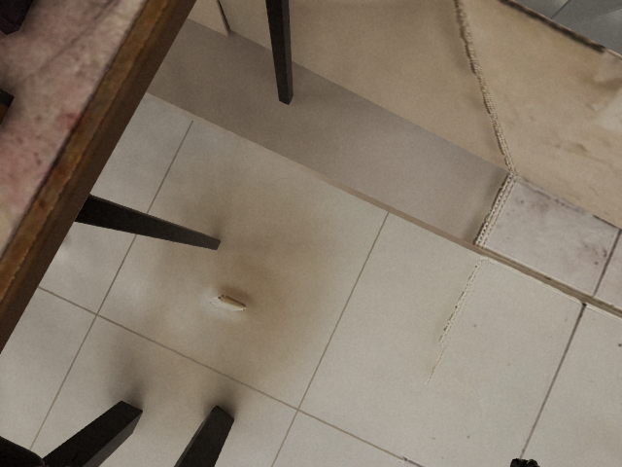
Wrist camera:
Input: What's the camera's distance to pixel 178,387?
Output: I'd say 898 millimeters.
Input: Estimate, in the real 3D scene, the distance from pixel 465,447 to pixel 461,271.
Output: They're about 313 millimeters apart.
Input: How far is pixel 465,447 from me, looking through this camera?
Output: The camera is 900 millimeters from pixel 465,447.
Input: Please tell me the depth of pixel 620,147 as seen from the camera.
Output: Its depth is about 592 millimeters.
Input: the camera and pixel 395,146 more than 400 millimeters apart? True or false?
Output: true
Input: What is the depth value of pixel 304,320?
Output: It's 910 millimeters away.
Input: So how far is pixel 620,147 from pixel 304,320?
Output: Roughly 557 millimeters in a straight line.
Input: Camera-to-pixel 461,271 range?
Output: It's roughly 921 millimeters from the lens.
